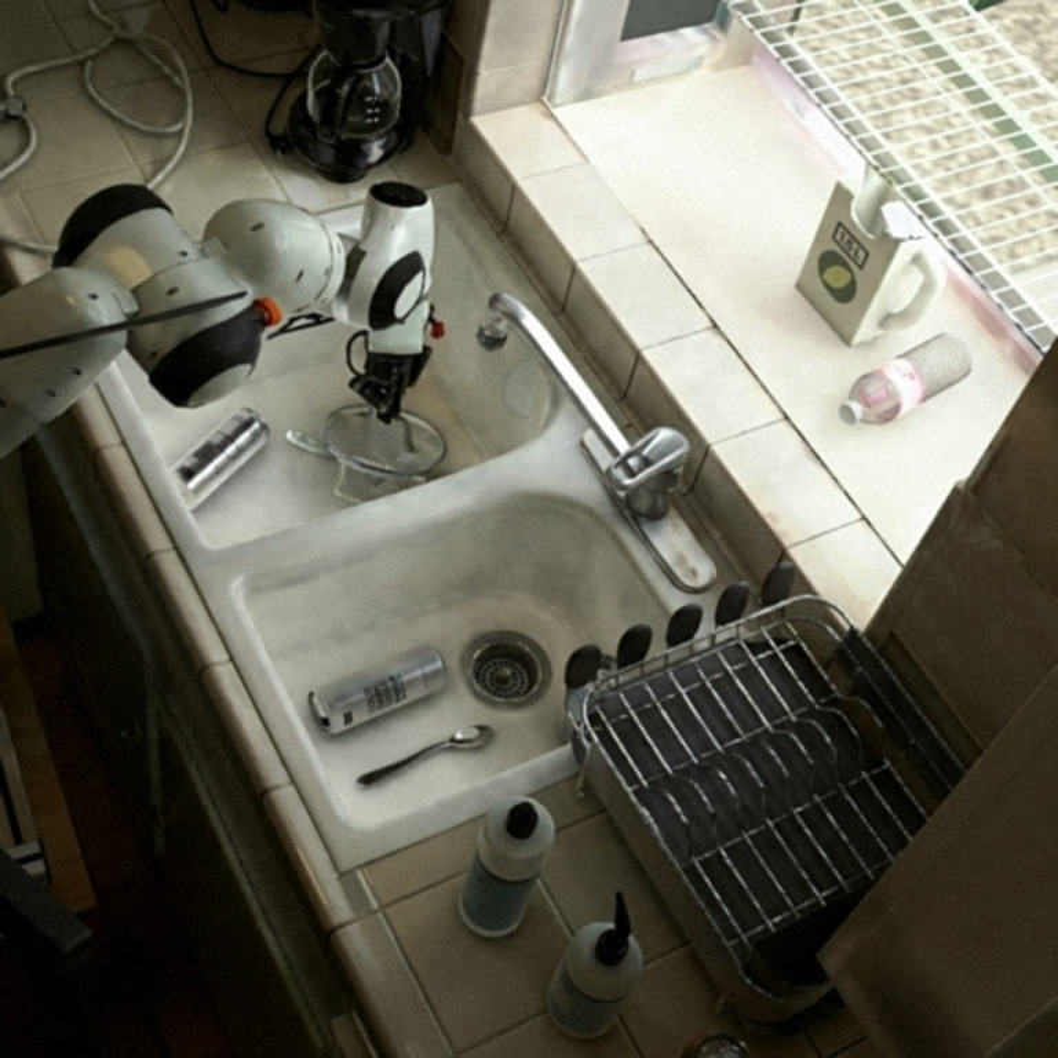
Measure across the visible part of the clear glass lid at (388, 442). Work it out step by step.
Actual size ≈ 16.7 cm
Edges: (322, 432), (447, 451)
Size in pixels = √((447 - 322)² + (451 - 432)²) = 126 px
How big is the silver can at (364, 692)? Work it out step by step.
Actual size ≈ 16.3 cm
Edges: (312, 715), (444, 659)
Size in pixels = √((444 - 312)² + (715 - 659)²) = 143 px
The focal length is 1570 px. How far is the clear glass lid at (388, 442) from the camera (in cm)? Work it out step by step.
Depth = focal length × actual size / size in pixels = 1570 × 16.7 / 126 = 208.1 cm
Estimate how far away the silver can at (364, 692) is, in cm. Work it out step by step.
Depth = focal length × actual size / size in pixels = 1570 × 16.3 / 143 = 179.0 cm
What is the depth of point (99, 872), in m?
2.40
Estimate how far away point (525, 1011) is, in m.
1.44
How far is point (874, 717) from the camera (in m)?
1.59
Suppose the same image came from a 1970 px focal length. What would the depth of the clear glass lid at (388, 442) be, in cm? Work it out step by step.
Depth = focal length × actual size / size in pixels = 1970 × 16.7 / 126 = 261.1 cm
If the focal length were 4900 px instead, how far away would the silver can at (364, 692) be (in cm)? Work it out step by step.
Depth = focal length × actual size / size in pixels = 4900 × 16.3 / 143 = 558.5 cm
